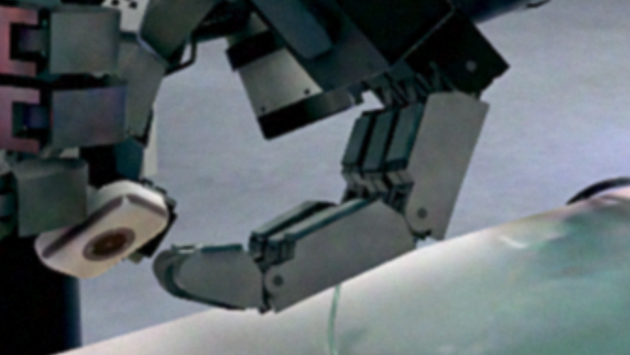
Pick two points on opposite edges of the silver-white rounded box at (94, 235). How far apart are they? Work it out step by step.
True span ≈ 5.3 cm
Endpoints: (50, 268), (154, 193)
Span in the image = sqrt((154 - 50)^2 + (268 - 193)^2) = 128 px
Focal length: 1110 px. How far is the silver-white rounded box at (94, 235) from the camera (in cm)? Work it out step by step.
Distance = focal length * true span / span in the image = 1110 * 5.3 / 128 = 46.0 cm
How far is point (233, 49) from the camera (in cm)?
72.4
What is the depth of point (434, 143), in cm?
41.1
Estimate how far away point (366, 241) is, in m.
0.401
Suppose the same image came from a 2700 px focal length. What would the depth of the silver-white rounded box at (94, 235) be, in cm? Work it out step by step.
Distance = focal length * true span / span in the image = 2700 * 5.3 / 128 = 111.8 cm
